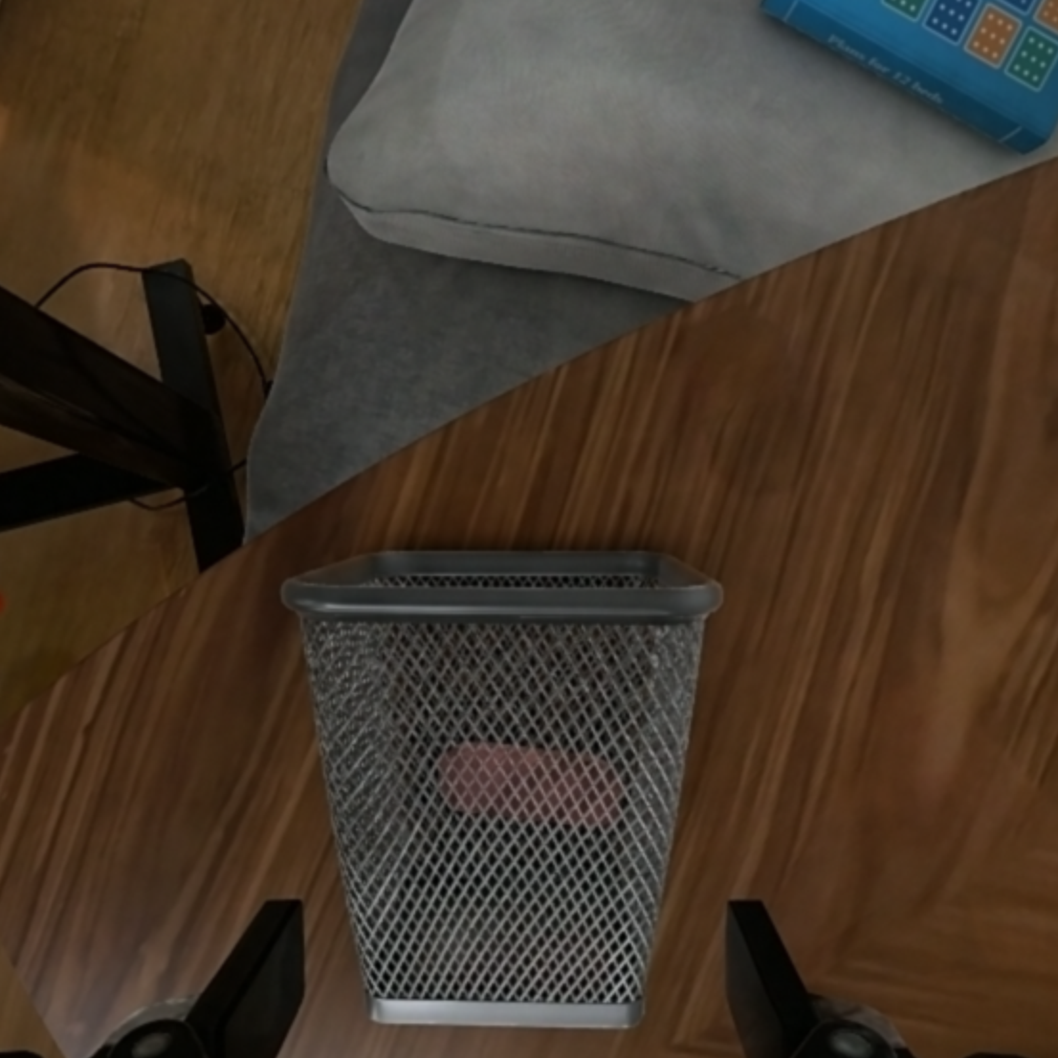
<question>For the grey mesh penholder seen at x=590, y=972, is its width over 17 cm? (yes/no)</question>
<answer>No.</answer>
<question>longest dimension the grey mesh penholder seen at x=590, y=972
[centimetres]</question>
<answer>Approximately 13.3 cm.</answer>
<question>Estimate depth: the grey mesh penholder seen at x=590, y=972. [centimetres]</question>
<answer>Approximately 20.3 cm.</answer>
